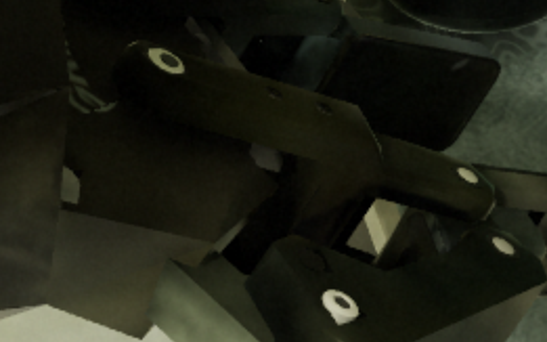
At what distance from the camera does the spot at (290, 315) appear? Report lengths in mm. 267 millimetres
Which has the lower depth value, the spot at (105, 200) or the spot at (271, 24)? the spot at (105, 200)
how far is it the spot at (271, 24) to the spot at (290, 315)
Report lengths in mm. 83 millimetres
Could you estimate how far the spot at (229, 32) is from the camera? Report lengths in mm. 332 millimetres
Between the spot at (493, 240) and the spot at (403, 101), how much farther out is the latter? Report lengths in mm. 66 millimetres
